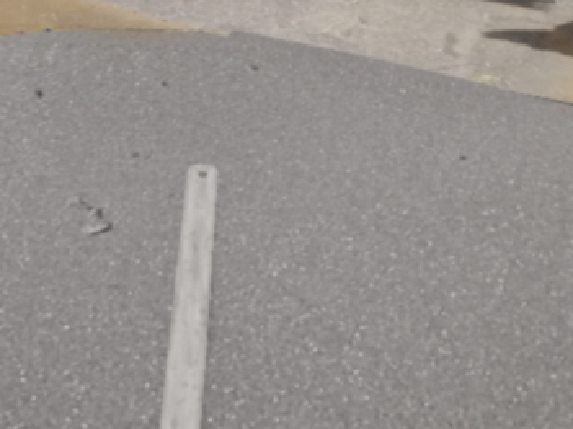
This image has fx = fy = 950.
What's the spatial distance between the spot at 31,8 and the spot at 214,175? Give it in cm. That's roughly 17.9 centimeters.
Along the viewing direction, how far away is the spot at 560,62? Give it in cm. It's roughly 50.0 centimeters from the lens.
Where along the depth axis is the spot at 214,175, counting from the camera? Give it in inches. Its depth is about 16.1 inches.
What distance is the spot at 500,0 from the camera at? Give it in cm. Depth: 54.6 centimeters.
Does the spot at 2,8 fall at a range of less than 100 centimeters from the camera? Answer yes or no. yes
